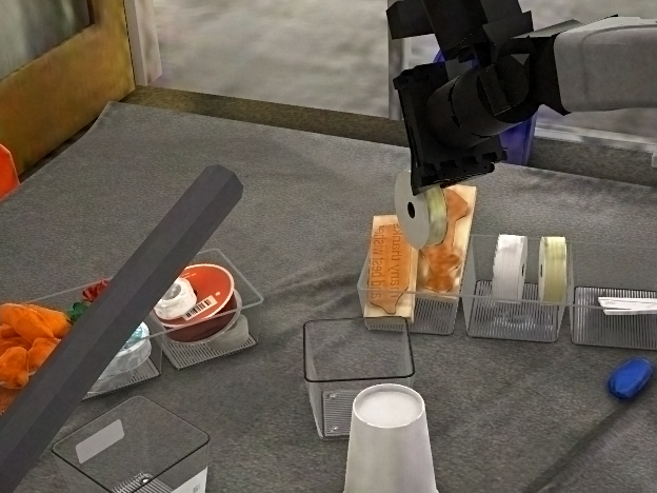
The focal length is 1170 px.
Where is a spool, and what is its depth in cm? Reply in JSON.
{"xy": [425, 231], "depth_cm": 108.8}
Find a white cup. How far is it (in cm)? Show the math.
Pixel: (392, 449)
Opposite edges: (346, 462), (432, 462)
Apparent size = 432 − 346 = 86 px
True size ≈ 7.3 cm
Depth = focal length × true size / apparent size = 1170 × 7.3 / 86 = 99.3 cm
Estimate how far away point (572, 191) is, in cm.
152.3
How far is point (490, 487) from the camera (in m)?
1.052
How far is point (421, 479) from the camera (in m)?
0.984
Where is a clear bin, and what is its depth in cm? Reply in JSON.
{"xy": [181, 480], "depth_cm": 99.2}
